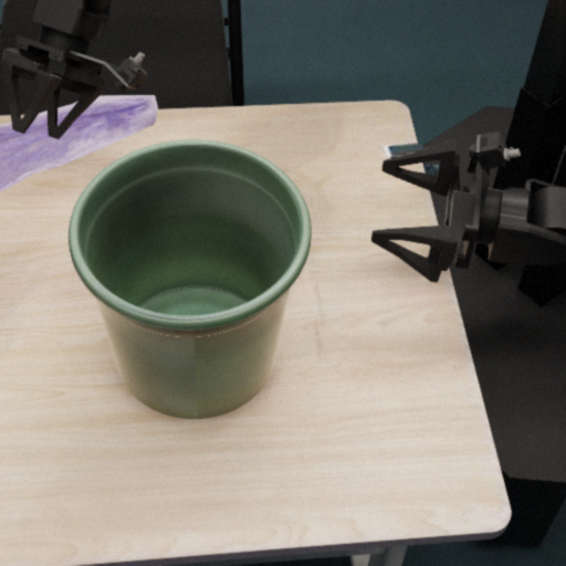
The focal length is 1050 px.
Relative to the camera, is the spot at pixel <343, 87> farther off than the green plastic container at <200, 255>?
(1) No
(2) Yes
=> 2
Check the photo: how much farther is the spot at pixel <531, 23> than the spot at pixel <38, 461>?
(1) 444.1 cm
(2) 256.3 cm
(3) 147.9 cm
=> 3
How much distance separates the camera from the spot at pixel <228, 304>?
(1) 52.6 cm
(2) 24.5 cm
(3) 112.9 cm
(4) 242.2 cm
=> 3
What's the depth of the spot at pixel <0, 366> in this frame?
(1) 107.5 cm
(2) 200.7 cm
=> 1
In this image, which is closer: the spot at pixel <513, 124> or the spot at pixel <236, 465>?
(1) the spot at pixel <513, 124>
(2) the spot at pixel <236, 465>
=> 2
